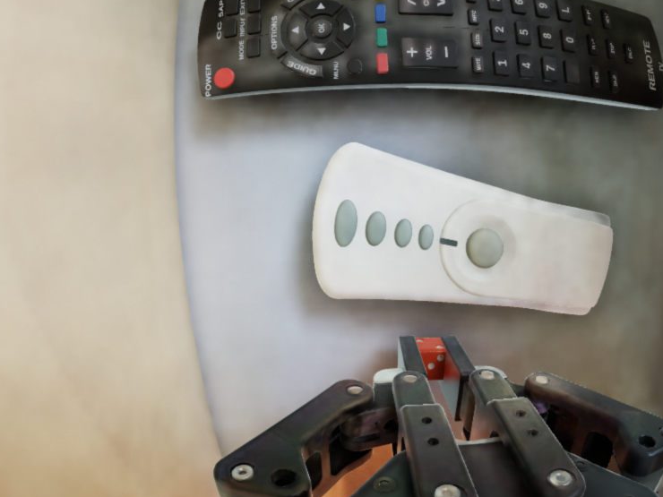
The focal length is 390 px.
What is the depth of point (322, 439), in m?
0.099
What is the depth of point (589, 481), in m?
0.073
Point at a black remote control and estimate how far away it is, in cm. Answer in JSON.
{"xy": [408, 22], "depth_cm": 12.7}
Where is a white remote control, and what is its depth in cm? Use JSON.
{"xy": [398, 234], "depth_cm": 13.7}
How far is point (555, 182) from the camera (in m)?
0.166
